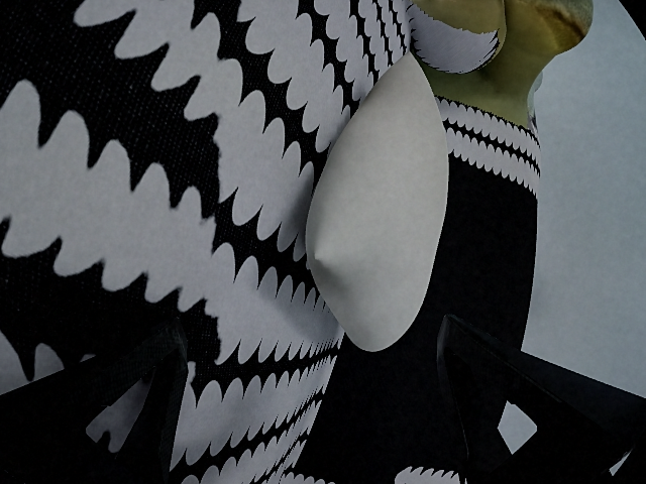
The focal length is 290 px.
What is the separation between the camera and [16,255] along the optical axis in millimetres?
46

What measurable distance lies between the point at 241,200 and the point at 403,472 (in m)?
0.43

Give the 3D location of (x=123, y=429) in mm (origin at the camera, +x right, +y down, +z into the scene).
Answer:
(-78, 73, 78)

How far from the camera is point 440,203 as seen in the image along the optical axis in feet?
0.65

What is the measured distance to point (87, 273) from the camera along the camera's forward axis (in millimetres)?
68

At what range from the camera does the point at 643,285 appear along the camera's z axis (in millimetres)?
361

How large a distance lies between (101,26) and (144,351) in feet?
0.32

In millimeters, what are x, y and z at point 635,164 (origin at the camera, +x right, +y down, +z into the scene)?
(832, -206, 431)

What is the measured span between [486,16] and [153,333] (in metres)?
0.47

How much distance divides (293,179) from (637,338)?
2.494 ft

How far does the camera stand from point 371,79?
9.55 inches

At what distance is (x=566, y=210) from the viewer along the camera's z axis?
0.49 metres

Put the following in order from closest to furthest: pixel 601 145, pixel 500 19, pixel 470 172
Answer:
pixel 500 19 < pixel 470 172 < pixel 601 145

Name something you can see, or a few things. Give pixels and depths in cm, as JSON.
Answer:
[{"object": "small white cushion", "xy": [388, 281], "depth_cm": 14.3}]

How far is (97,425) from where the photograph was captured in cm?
6.8

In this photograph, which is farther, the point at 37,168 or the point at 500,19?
the point at 500,19

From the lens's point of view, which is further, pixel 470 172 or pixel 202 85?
pixel 470 172

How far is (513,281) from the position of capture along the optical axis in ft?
1.26
